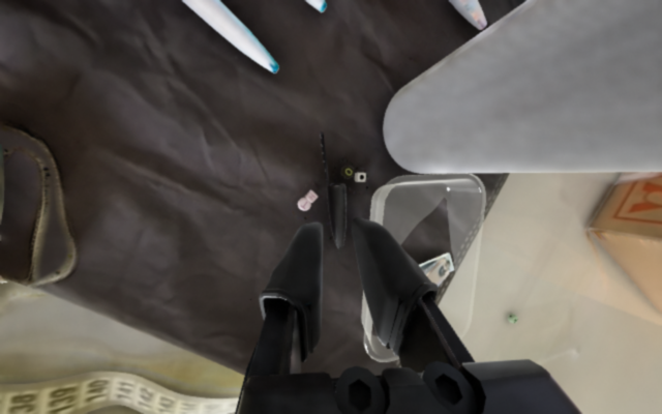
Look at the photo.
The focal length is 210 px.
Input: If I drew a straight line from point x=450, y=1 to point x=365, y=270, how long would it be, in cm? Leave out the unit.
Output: 14.5
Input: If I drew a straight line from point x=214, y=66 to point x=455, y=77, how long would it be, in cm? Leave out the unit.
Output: 9.6
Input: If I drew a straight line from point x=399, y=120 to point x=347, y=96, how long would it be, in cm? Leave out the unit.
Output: 3.3
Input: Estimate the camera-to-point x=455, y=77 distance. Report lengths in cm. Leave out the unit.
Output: 6.5
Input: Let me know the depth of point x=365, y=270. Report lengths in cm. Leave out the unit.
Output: 7.7
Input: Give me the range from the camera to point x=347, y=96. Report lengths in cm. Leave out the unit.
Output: 10.9
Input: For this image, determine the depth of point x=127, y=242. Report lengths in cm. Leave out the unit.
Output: 9.0
